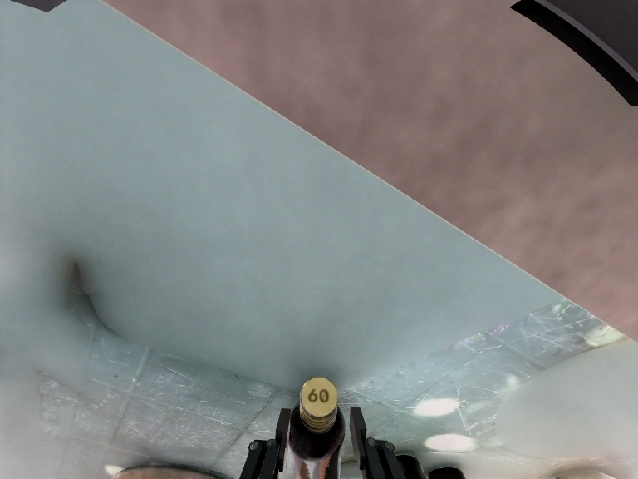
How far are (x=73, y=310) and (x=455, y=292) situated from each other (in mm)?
271

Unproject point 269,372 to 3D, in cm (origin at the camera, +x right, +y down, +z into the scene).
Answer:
(-4.2, 11.3, 19.1)

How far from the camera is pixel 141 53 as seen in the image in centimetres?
10.0

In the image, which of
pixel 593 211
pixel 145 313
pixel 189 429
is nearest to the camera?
pixel 145 313

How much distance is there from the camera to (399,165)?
0.826 m

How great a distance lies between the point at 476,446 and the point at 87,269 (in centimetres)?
38.7

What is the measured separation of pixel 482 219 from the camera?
912mm

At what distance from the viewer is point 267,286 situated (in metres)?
0.153

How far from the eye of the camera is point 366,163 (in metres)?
0.824

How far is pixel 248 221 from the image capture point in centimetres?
13.3

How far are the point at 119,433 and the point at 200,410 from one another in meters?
0.103

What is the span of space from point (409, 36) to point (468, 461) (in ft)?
3.126

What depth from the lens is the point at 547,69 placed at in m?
0.702

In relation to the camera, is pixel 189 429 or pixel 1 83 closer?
pixel 1 83

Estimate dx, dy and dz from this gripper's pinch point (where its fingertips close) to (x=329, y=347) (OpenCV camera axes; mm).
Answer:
(7, -46, 13)

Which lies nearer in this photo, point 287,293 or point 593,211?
point 287,293

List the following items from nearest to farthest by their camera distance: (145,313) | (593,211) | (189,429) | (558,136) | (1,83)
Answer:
(1,83)
(145,313)
(189,429)
(558,136)
(593,211)

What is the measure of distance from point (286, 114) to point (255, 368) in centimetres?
77.8

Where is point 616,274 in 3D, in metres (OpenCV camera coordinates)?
(1.345, 0.159, 1.021)

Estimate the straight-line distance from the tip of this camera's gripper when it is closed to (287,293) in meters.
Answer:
0.096

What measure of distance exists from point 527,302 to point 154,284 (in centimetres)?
25.6

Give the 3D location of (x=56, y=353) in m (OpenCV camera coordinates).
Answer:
(-0.211, 0.091, 0.183)

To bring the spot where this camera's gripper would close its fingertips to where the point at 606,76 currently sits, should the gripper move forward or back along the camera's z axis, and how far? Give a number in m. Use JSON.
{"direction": "back", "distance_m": 0.154}

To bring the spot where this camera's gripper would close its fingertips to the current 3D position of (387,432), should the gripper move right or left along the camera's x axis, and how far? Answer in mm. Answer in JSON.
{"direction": "right", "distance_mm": 68}

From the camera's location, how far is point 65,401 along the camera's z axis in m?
0.210

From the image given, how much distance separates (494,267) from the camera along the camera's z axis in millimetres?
145

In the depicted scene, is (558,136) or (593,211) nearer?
(558,136)
